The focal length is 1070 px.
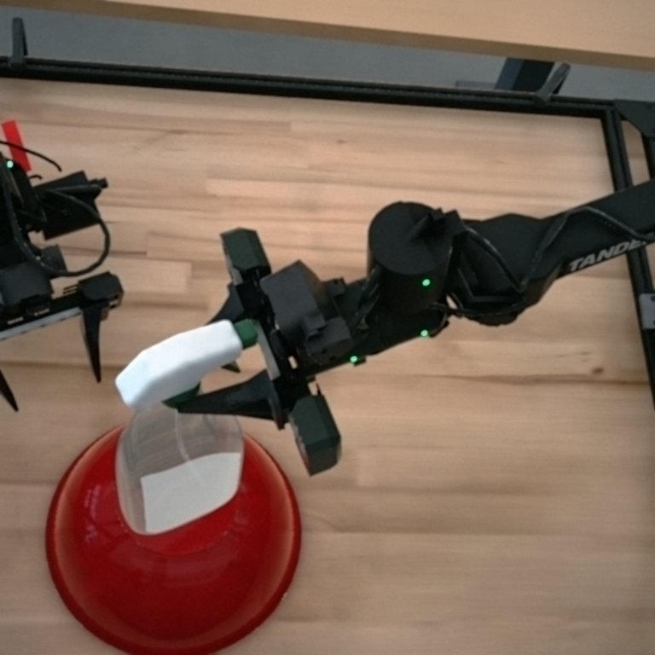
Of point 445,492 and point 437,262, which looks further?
point 445,492

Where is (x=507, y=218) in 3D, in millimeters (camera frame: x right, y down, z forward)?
(135, -82, 807)

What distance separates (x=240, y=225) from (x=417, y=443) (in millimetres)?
336

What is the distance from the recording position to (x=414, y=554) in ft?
3.66

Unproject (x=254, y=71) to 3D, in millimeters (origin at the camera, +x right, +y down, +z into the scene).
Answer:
(-172, -606, 2533)

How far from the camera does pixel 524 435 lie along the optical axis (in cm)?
119.8

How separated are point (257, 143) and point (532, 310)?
39.6cm

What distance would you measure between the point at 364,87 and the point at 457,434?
19.00 inches

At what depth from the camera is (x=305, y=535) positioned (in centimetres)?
110.8

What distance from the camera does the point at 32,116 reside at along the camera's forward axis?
4.295ft

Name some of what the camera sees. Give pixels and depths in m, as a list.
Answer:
- clear spray bottle (185, 461): 0.847 m

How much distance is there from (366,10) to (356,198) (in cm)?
27.3

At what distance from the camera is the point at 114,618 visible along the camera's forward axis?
998 millimetres

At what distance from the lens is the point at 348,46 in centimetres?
261.2

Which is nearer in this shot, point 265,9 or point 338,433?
point 338,433

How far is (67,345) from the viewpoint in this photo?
1.17 m

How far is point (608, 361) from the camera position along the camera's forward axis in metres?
1.26

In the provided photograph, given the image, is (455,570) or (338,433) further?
(455,570)
